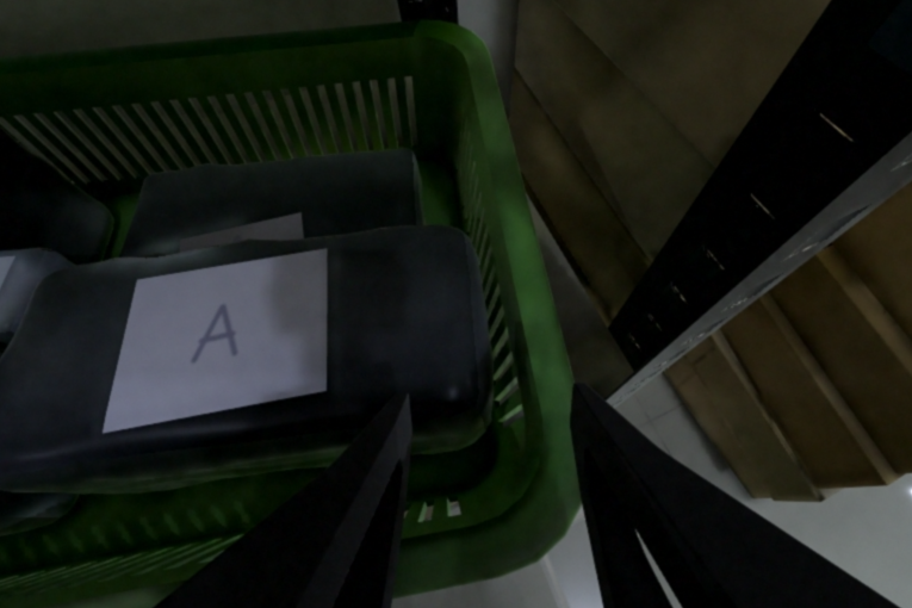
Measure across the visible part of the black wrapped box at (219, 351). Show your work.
Actual size ≈ 9.4 cm
Edges: (205, 246), (236, 476)
Size in pixels = √((236 − 205)² + (476 − 246)²) = 232 px
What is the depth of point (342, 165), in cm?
25.1
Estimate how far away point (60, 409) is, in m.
0.150
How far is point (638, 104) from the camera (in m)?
0.263
